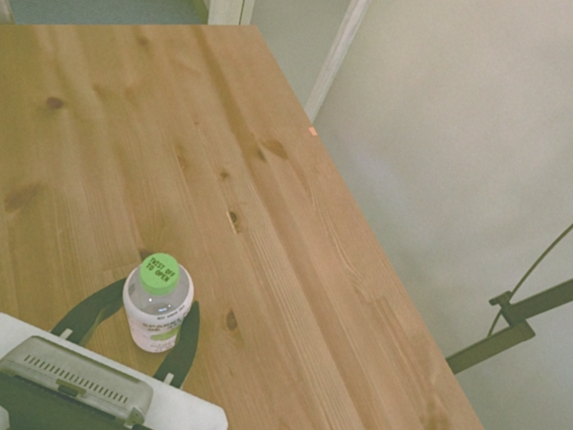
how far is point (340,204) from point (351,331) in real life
Roughly 21.6 cm

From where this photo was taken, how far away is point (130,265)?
Roughly 48.2 cm

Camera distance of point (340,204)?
Roughly 63.5 cm

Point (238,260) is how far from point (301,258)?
Roughly 9.7 cm

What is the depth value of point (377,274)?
Roughly 58.4 cm

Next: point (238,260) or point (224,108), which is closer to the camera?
Point (238,260)

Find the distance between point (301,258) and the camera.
Roughly 56.0 cm

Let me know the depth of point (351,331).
Roughly 52.3 cm

